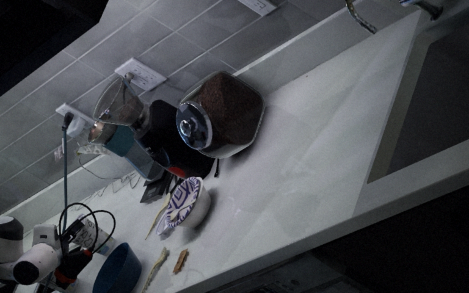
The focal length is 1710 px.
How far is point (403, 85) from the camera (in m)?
3.888
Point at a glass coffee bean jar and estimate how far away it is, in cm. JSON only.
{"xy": [233, 111], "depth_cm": 445.6}
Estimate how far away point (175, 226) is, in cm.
447.2
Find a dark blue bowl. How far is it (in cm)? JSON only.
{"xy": [122, 261], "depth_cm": 477.1}
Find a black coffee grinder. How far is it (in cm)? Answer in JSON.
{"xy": [148, 119], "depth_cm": 460.1}
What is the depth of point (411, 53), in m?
3.926
